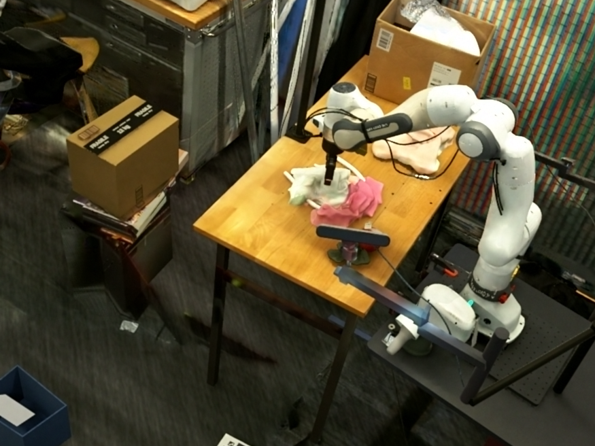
(1) Before I do anything, I need to know how wide the taped cardboard box at (127, 147) is. I need it in m.
Solution: roughly 0.44 m
(2) If I'm looking through this camera, how far away is the taped cardboard box at (127, 147), in m?
Solution: roughly 2.77 m
